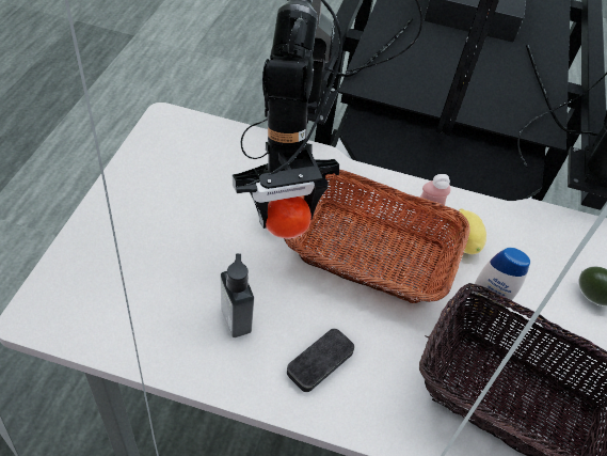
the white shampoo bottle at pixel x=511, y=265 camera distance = 0.92 m
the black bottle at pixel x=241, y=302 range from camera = 0.92 m
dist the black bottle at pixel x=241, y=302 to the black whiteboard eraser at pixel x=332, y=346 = 0.17 m
